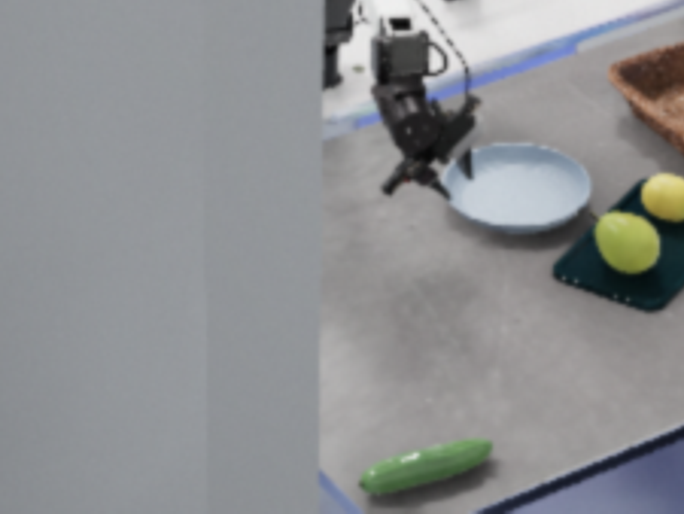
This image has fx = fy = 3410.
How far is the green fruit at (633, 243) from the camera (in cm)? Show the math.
Real size ≈ 8.2 cm
Opposite edges: (595, 243), (659, 243)
Size in the image = 659 − 595 = 64 px
Distance from the camera = focal length × real size ÷ size in the image = 3410 × 8.2 ÷ 64 = 436.9 cm
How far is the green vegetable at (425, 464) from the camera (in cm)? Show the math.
Real size ≈ 16.6 cm
Opposite edges: (358, 482), (491, 447)
Size in the image = √((491 − 358)² + (482 − 447)²) = 138 px
Distance from the camera = focal length × real size ÷ size in the image = 3410 × 16.6 ÷ 138 = 410.2 cm
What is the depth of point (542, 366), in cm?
420.6
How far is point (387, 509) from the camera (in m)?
3.95
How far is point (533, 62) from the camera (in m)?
5.07
